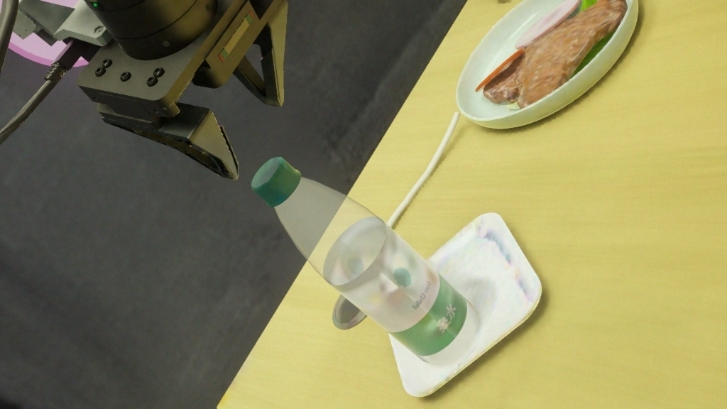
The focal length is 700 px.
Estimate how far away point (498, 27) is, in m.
0.830
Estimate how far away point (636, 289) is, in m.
0.491
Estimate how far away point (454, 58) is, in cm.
92.0
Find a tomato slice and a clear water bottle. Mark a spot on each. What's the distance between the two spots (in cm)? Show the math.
Tomato slice: at (481, 86), depth ≈ 75.8 cm
Clear water bottle: at (400, 280), depth ≈ 51.7 cm
Gap in the image plane ≈ 20.8 cm
Depth gap = 75.8 - 51.7 = 24.1 cm
Distance = sqrt(gap in the image plane^2 + depth gap^2) = sqrt(20.8^2 + 24.1^2) = 31.8 cm
